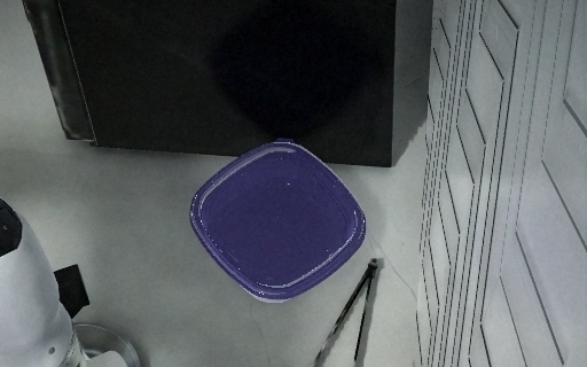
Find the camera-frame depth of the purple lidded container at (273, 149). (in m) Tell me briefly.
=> Approximately 1.61 m.
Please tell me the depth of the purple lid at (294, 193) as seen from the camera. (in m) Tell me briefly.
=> About 1.59 m.
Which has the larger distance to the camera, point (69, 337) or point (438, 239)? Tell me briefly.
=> It would be point (438, 239).
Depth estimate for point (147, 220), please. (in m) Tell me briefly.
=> Around 1.63 m.
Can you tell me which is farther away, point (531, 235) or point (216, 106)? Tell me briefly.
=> It would be point (216, 106).
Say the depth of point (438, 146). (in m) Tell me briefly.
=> Looks like 1.50 m.
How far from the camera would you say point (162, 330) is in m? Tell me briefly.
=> Approximately 1.57 m.
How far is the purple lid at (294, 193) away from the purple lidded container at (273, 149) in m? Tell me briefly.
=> Somewhere around 0.06 m.
